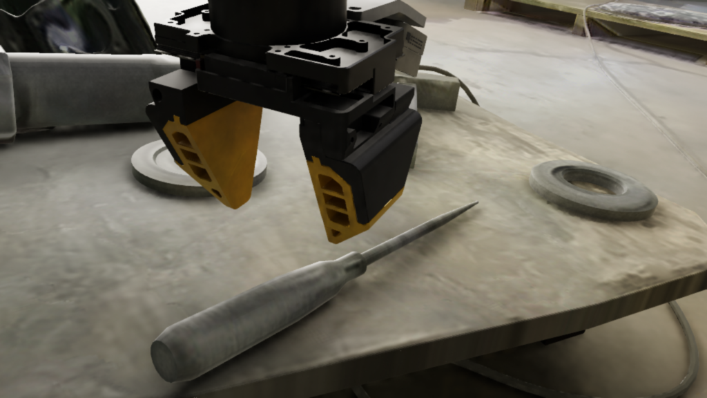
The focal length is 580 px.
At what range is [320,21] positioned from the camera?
225 millimetres

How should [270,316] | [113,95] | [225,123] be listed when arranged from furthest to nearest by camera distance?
[113,95] → [225,123] → [270,316]

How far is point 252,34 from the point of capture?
22.2cm

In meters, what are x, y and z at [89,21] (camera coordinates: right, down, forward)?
(-0.285, -0.192, 0.629)

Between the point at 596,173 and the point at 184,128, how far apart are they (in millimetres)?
369

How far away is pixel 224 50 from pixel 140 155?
222 millimetres

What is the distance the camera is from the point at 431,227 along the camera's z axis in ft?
1.24

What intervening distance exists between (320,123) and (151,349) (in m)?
0.11

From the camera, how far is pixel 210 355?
23.4 cm

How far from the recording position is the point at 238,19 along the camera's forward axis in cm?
22.1

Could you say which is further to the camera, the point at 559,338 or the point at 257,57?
the point at 559,338

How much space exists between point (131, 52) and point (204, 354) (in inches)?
20.39

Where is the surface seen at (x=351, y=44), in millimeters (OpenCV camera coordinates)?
(-1, -62, 233)

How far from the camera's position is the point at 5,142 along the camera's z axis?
0.44 metres

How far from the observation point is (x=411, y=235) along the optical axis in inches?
14.17

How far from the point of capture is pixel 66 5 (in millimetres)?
612

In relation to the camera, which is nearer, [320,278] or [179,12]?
[179,12]
